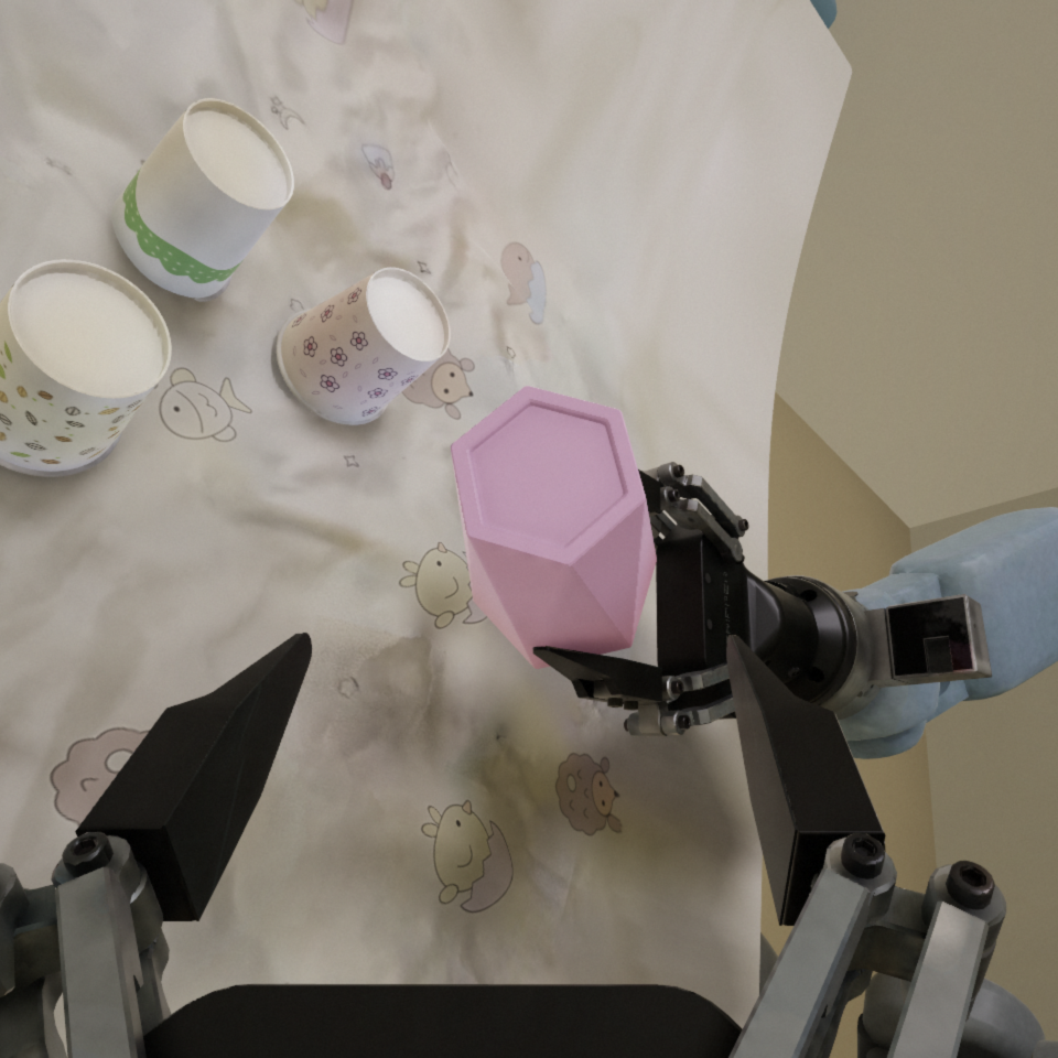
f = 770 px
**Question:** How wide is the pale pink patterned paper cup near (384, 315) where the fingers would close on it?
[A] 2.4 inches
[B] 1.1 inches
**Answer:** [A] 2.4 inches

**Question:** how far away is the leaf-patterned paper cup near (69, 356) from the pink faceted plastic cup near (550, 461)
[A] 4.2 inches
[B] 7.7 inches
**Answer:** [B] 7.7 inches

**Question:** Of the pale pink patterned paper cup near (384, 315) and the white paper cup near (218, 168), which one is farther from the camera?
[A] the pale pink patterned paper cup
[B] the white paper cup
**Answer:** [A] the pale pink patterned paper cup

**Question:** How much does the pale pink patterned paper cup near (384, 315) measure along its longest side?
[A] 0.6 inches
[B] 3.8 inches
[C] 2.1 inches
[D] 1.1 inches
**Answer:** [B] 3.8 inches

